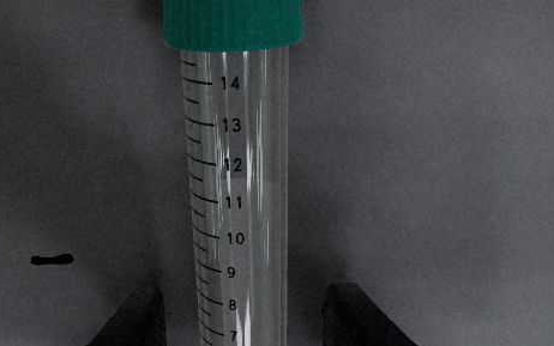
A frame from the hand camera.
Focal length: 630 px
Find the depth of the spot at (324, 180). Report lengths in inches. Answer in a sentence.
The spot at (324, 180) appears at a camera distance of 4.6in.
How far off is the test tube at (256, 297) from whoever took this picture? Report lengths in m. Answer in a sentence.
Relative to the camera, the test tube at (256, 297) sits at a depth of 0.104m.
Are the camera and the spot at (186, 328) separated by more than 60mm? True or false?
True
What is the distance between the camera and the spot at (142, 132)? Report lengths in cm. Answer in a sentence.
Seen from the camera, the spot at (142, 132) lies at a depth of 11.1cm.
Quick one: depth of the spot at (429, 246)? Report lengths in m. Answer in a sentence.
The spot at (429, 246) appears at a camera distance of 0.123m.
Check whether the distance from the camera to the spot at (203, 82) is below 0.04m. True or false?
False
